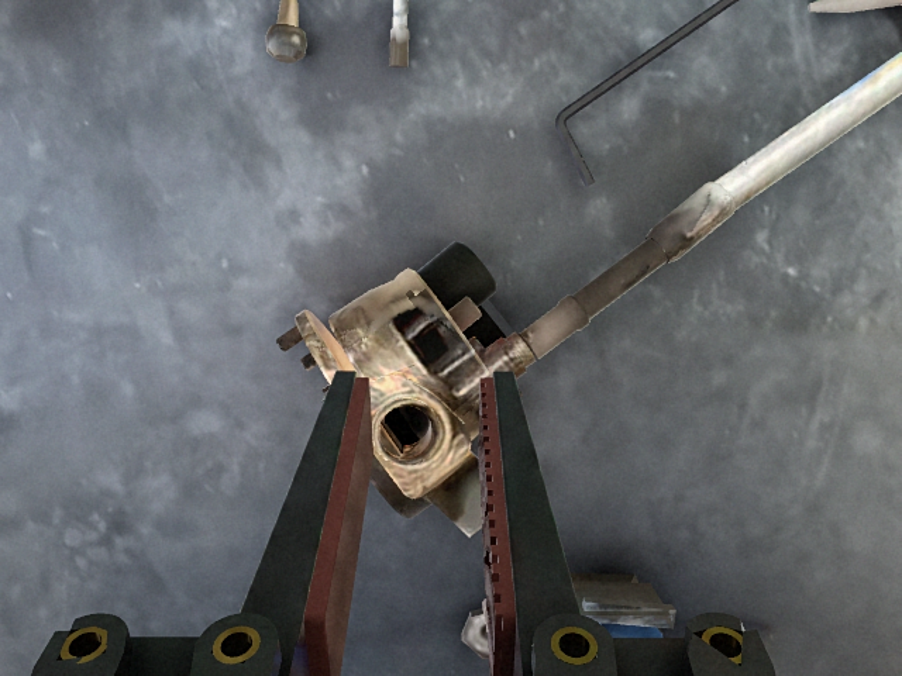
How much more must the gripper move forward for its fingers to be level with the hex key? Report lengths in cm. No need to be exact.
Roughly 12 cm.
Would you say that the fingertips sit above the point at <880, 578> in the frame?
Yes.
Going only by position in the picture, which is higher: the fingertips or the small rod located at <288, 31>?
The small rod located at <288, 31>.
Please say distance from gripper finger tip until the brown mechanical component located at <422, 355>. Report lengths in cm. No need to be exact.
Roughly 4 cm.
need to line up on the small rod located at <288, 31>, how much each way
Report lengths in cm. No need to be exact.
Left 4 cm, then up 7 cm.
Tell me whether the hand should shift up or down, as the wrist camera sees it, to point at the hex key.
Up.
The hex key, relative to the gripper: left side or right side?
Right.
